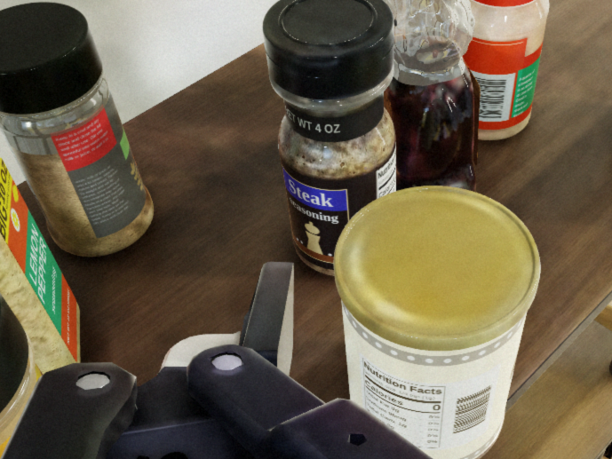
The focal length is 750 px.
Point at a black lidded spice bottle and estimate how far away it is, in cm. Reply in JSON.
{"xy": [91, 211], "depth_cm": 37.6}
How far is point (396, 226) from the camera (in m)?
0.269
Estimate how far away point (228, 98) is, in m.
0.483
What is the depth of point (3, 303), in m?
0.211
